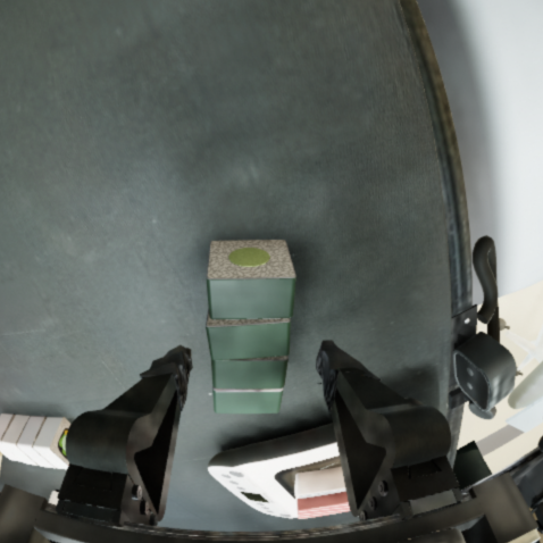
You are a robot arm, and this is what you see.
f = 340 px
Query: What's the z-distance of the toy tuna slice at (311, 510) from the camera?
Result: Approximately 0.21m
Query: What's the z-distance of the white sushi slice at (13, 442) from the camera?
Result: Approximately 0.21m
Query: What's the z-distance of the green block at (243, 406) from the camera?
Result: Approximately 0.17m
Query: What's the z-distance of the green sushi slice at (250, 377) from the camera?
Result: Approximately 0.16m
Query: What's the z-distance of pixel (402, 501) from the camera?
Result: Approximately 0.07m
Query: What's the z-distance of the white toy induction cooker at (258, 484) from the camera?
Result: Approximately 0.24m
